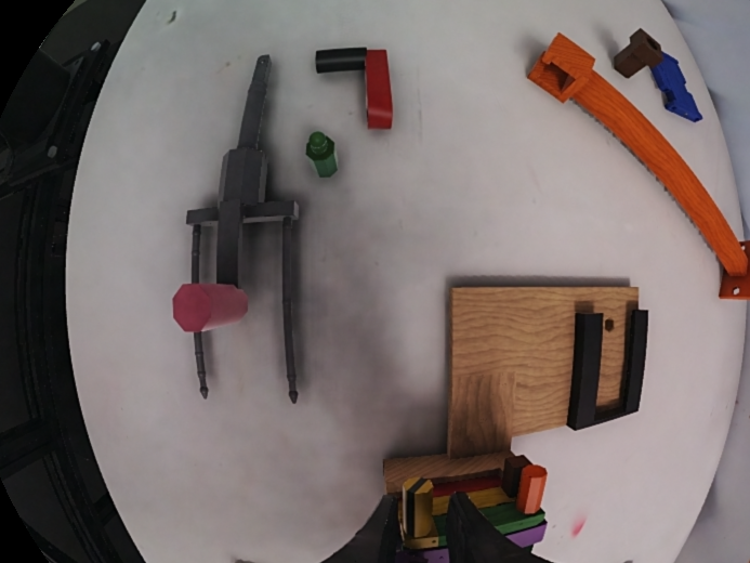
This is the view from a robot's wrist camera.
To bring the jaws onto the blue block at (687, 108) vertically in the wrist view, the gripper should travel 29 centimetres up.
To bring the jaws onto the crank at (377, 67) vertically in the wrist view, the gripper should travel 22 centimetres up.
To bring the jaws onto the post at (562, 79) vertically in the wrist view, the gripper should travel 25 centimetres up.
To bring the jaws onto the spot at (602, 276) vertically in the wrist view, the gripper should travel 11 centimetres up.
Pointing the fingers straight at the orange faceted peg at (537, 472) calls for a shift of 5 centimetres to the right and 1 centimetre up.
